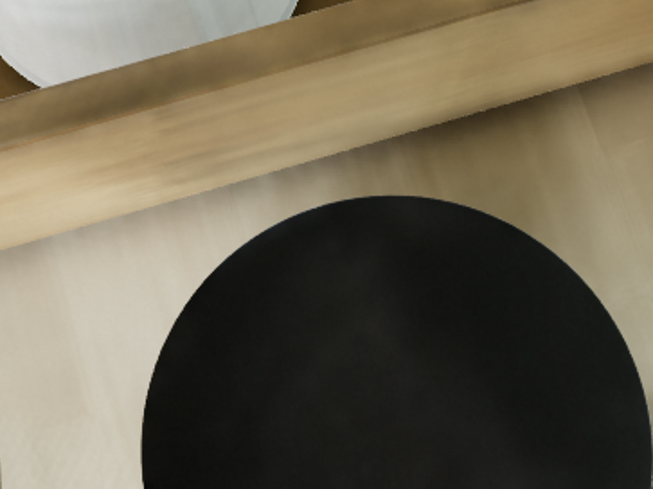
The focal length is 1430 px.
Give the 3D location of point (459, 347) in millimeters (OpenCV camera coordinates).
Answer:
(13, 10, 138)

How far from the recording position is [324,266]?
0.140 metres

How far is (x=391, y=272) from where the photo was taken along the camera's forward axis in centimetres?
14.0

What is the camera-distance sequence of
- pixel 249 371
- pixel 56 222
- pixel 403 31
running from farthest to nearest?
pixel 56 222 > pixel 403 31 > pixel 249 371

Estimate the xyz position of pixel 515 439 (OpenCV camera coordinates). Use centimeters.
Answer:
(1.8, 1.8, 13.6)

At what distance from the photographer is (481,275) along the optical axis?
0.458ft

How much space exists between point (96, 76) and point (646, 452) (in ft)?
0.340

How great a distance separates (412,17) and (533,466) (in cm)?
9.1

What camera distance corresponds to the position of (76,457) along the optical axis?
0.245 m

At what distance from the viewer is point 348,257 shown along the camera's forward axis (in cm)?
14.0

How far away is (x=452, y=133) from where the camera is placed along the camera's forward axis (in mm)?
259

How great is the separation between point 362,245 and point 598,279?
4.77 inches

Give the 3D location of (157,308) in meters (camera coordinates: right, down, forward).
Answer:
(-0.030, 0.011, 0.251)

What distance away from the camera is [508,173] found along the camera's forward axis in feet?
0.843

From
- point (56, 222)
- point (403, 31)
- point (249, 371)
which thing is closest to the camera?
point (249, 371)

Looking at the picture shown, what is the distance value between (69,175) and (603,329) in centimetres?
10.9

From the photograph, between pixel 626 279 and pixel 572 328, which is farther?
pixel 626 279

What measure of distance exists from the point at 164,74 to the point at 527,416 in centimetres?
9.1

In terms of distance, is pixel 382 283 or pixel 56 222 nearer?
pixel 382 283

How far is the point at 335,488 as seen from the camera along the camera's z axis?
0.135m

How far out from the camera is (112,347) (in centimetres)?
24.9
